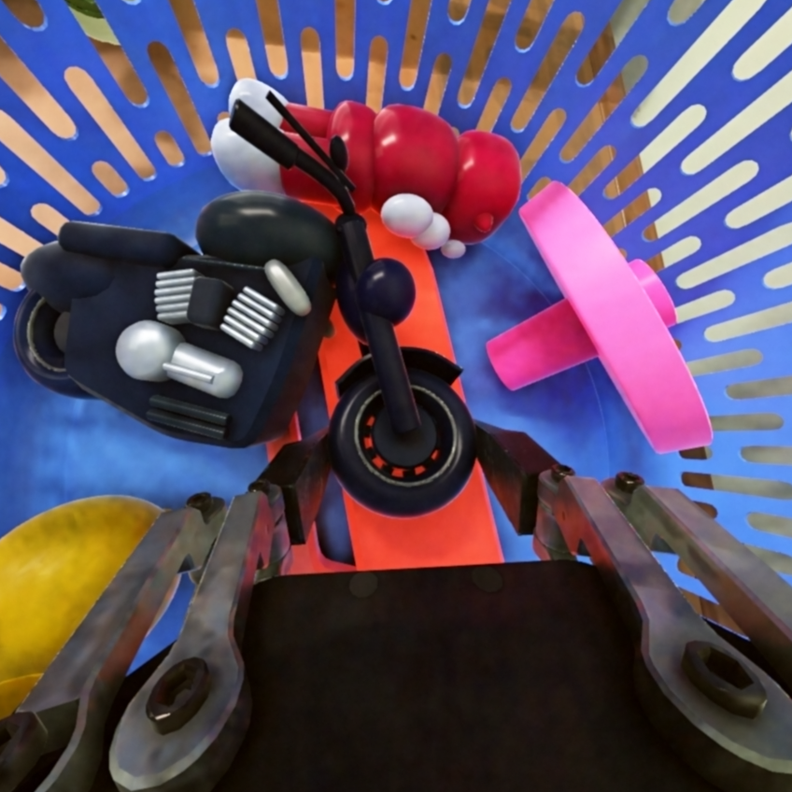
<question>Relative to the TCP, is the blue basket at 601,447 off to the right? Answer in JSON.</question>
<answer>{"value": true}</answer>
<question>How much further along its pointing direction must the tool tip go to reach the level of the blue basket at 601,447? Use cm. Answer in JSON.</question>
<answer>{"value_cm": 4.7}</answer>
